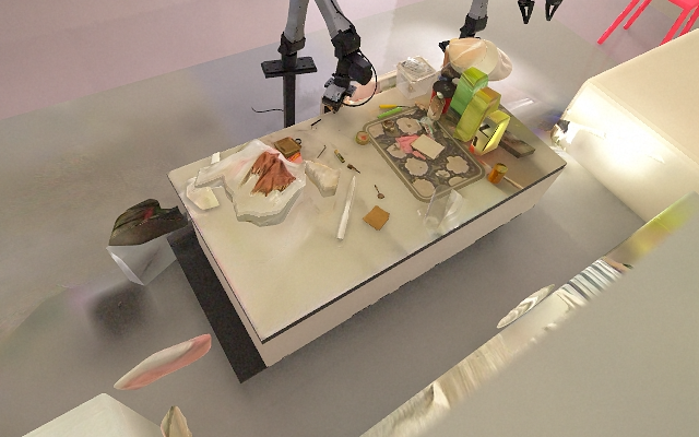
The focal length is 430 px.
- What's the range from the camera to the plastic bag seen at (284, 202) in feet? Tell me briefly.
- The range from the camera to the plastic bag seen at (284, 202) is 4.2 feet.
- How far is the dark rectangular block seen at (508, 139) from where the picture was taken in feet? Tell me briefly.
- The camera sees the dark rectangular block seen at (508, 139) at a depth of 5.2 feet.
- Please tell me the depth of the surface at (465, 117) as seen from the camera. Use feet. Tell me briefly.
- Relative to the camera, the surface at (465, 117) sits at a depth of 4.9 feet.
- What's the depth of the surface at (501, 141) in this frame in feet? Tell me briefly.
- In this image, the depth of the surface at (501, 141) is roughly 5.2 feet.
